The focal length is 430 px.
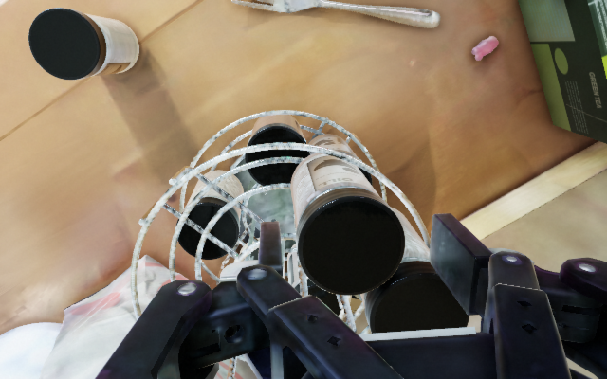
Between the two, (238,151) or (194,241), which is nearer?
(238,151)

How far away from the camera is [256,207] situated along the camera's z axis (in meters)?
0.404

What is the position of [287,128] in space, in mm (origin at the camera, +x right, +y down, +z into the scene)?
(-11, -41, 287)

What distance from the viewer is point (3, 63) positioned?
362 mm

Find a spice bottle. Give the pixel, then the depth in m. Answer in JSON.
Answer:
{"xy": [119, 35], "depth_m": 0.322}

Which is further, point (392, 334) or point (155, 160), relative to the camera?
point (155, 160)

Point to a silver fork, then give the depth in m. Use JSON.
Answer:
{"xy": [290, 7], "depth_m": 0.360}

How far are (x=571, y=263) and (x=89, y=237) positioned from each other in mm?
409

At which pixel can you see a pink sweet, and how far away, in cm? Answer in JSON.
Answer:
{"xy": [485, 49], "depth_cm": 37.5}

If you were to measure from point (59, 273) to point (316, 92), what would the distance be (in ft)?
1.014

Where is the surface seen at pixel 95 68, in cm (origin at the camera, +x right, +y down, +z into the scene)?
(-14.0, -8.1, 28.6)

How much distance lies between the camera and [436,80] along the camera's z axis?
1.275 feet

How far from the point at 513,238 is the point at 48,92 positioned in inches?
16.66

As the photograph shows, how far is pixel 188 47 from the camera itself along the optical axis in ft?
1.204

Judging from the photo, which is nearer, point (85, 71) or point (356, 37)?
point (85, 71)

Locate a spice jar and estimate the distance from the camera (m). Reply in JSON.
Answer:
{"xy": [328, 215], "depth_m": 0.170}

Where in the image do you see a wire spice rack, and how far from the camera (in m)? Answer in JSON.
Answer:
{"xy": [272, 207], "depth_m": 0.404}

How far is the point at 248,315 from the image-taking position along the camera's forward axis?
11.5 cm

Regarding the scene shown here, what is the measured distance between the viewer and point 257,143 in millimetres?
288

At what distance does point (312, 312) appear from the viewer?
95 millimetres

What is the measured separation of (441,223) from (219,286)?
0.084m

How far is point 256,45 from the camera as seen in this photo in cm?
37.0
